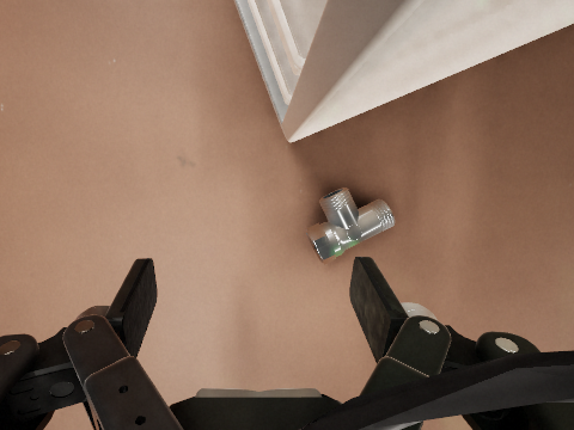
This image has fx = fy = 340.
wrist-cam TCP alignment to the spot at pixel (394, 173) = 9.9 centimetres right, then 0.9 centimetres up
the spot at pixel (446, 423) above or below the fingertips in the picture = below
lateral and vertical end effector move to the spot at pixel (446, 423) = 15.4 centimetres right, then 17.8 centimetres down
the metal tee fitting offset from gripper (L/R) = 6.7 centimetres right
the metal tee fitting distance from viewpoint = 22.2 centimetres
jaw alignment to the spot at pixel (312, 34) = 2.3 centimetres right, then 9.1 centimetres up
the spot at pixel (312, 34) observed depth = 13.5 centimetres
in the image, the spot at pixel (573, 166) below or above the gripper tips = above
